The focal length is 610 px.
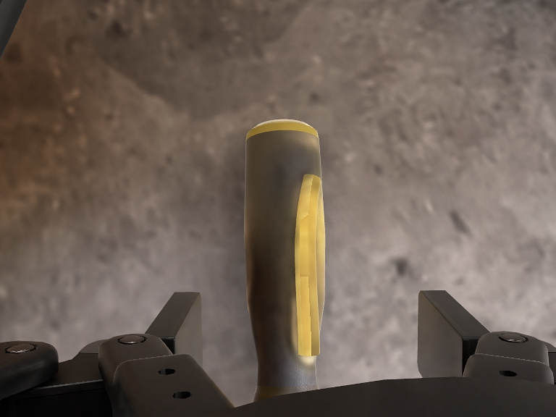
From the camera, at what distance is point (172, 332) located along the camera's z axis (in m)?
0.120

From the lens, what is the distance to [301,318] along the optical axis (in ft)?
0.680

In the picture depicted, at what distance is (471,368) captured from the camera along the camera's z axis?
85 mm

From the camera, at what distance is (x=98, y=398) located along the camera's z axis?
104 mm

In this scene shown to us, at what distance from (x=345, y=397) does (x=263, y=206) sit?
0.630 feet

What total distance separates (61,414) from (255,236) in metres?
0.122

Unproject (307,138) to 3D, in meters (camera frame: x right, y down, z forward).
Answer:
(0.011, -0.026, 0.226)

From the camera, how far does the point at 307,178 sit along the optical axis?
0.219m

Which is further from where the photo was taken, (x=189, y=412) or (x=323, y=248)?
(x=323, y=248)

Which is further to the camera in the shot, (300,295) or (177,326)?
(300,295)

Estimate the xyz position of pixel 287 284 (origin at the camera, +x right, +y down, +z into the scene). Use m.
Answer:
(0.003, 0.026, 0.211)

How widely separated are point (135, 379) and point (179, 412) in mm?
13

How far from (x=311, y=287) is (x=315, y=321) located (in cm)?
1.2

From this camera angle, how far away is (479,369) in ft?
0.276

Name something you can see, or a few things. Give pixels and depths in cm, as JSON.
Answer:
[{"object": "yellow handled screwdriver", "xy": [298, 231], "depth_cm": 21.3}]

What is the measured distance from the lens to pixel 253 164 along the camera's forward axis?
22.6cm

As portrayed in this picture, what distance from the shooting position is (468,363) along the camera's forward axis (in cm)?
8.9

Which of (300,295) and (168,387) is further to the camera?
(300,295)
